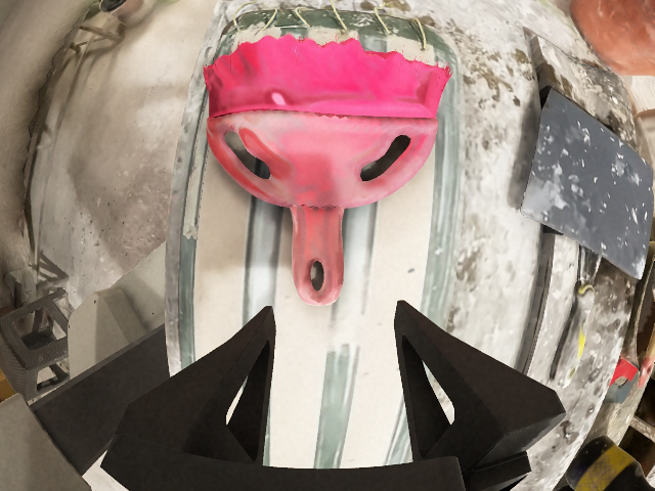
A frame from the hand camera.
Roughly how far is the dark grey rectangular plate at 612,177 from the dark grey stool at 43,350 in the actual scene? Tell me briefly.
Just about 153.7 centimeters.

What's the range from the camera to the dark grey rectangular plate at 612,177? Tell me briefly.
Somewhere near 18.2 centimeters.

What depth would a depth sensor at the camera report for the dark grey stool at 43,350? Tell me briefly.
About 63.7 centimeters.

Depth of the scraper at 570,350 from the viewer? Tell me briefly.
That's 18.7 centimeters.

